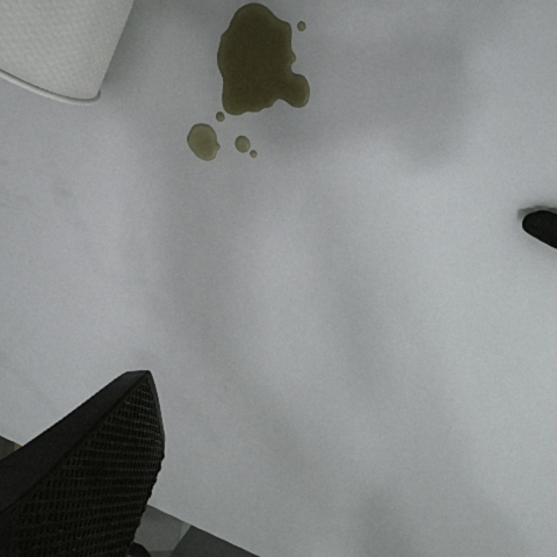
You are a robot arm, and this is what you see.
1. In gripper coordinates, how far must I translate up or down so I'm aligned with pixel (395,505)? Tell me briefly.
Move 0.197 m down.
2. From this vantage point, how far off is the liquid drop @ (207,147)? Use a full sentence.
The liquid drop @ (207,147) lies at roughly 0.291 m from the camera.
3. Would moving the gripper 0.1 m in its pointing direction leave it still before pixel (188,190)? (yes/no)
Yes.
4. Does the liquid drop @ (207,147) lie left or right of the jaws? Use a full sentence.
Relative to my fingers, the liquid drop @ (207,147) is on my left.
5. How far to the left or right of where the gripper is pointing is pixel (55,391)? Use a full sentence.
Seen from the wrist camera, pixel (55,391) is offset from the fingertips by 0.216 m left.
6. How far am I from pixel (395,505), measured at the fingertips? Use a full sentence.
The gap from the gripper tips to pixel (395,505) is around 0.245 m.
